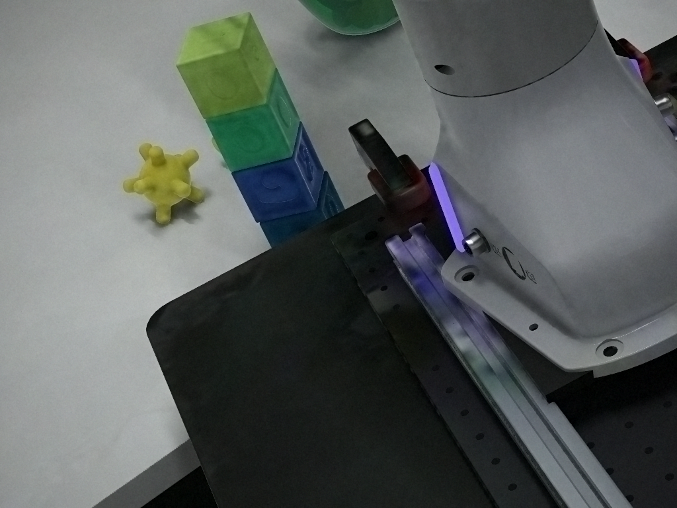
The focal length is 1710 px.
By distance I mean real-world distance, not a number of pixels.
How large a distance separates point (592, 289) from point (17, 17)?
1.24 meters

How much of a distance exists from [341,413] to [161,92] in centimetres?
74.0

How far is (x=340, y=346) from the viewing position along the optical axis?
1.16 meters

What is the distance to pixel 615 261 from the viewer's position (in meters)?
0.97

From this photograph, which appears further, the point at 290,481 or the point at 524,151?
the point at 290,481

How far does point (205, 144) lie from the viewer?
164.9cm

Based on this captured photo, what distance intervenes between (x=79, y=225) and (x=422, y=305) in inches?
22.78

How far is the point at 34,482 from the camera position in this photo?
1338 millimetres

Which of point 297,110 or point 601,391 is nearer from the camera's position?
point 601,391

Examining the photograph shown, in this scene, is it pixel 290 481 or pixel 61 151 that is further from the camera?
pixel 61 151

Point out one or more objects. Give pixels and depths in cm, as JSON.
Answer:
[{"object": "blue cube", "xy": [276, 186], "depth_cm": 137.9}, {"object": "lime green cube", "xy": [219, 81], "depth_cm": 132.1}, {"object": "yellow microbe shaped toy", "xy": [162, 178], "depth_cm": 153.6}]

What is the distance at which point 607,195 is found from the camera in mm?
972

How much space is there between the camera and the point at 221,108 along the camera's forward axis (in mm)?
1337

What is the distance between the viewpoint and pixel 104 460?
1.33m

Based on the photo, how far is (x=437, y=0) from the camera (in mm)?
950

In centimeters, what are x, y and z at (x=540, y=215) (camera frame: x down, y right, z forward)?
(-2.2, 11.6, 98.0)

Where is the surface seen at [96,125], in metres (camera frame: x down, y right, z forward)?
(-0.133, -0.250, 1.763)

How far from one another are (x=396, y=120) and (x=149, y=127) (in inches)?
11.53
